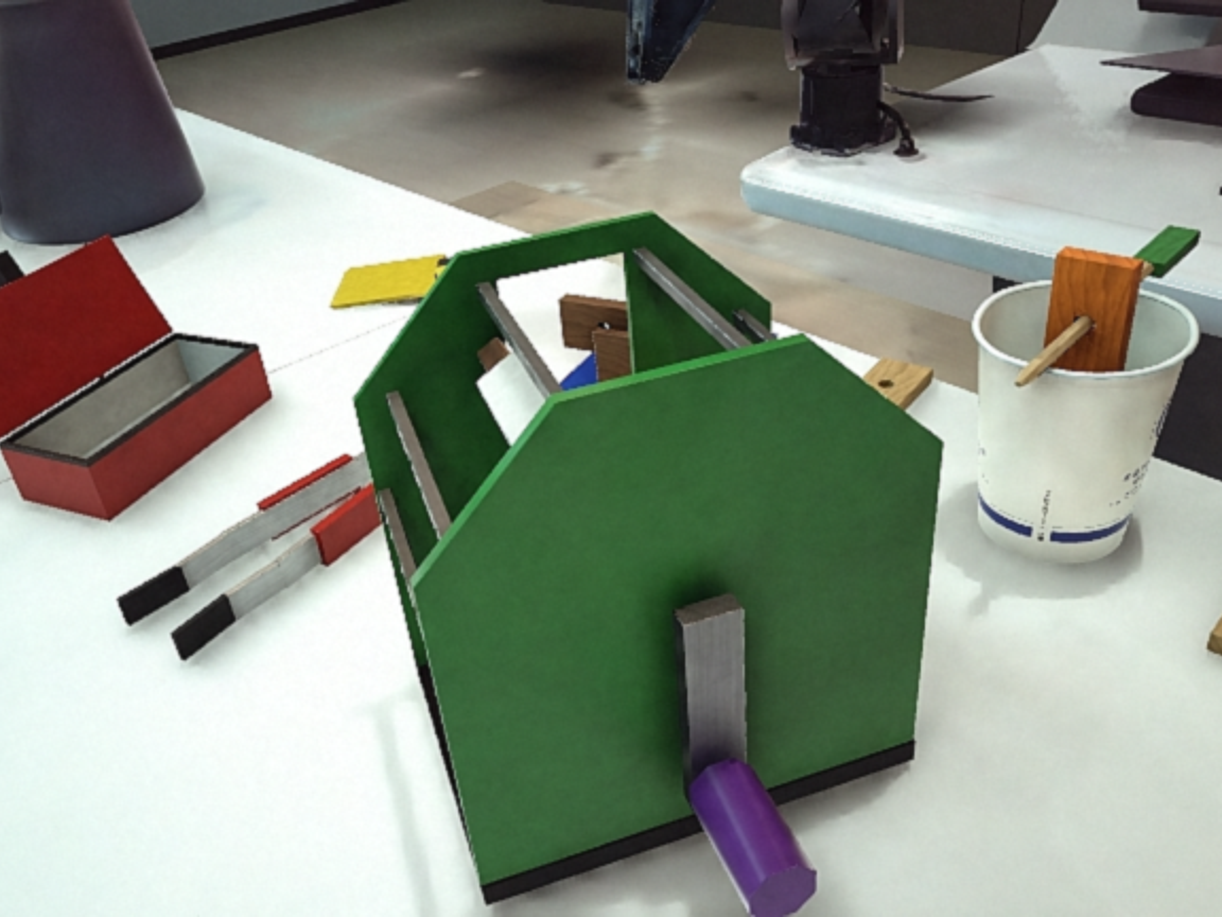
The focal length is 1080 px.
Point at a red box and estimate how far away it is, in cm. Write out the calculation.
Location: (79, 332)
Edges: (28, 274), (177, 470)
Apparent span = sqrt((177 - 28)^2 + (470 - 274)^2) = 246 px
Actual span: about 12.3 cm
Depth = focal length * actual span / apparent span = 1080 * 12.3 / 246 = 54.0 cm
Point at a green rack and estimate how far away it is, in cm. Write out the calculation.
Location: (762, 518)
Edges: (407, 634), (937, 508)
Apparent span = sqrt((937 - 407)^2 + (634 - 508)^2) = 545 px
Actual span: about 13.9 cm
Depth = focal length * actual span / apparent span = 1080 * 13.9 / 545 = 27.5 cm
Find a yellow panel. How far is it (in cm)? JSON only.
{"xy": [387, 283], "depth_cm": 68.5}
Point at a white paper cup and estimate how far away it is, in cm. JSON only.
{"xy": [1066, 485], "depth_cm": 38.0}
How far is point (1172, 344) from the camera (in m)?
0.385
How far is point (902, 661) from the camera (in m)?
0.307
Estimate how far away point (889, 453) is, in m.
0.266
